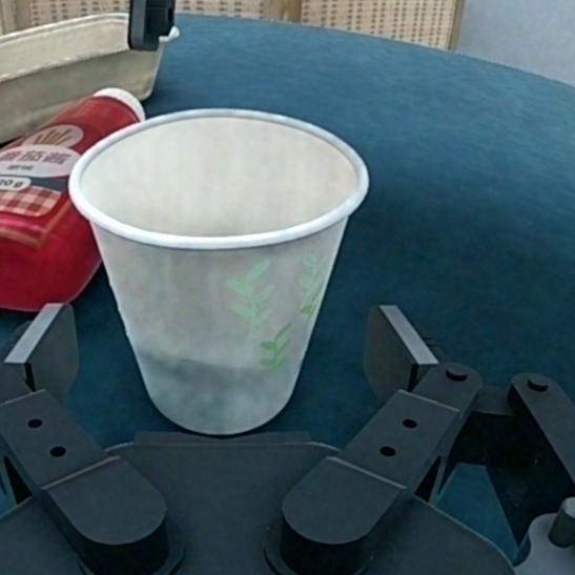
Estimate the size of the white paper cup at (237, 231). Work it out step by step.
Actual size: about 8.9 cm
Opposite edges: (190, 110), (296, 380)
Size in the image = sqrt((296 - 190)^2 + (380 - 110)^2) = 290 px
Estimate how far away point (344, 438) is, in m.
0.164
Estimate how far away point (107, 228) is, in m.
0.107
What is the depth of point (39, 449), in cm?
7.3
